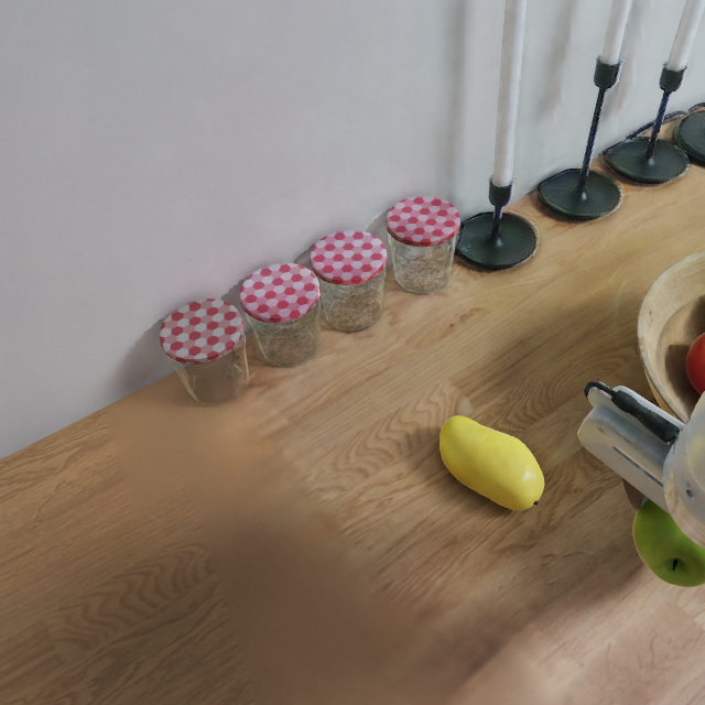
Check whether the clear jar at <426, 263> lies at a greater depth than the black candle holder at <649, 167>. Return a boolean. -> false
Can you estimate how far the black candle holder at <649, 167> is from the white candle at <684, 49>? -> about 16.9 cm
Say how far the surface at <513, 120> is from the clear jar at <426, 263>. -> about 18.9 cm
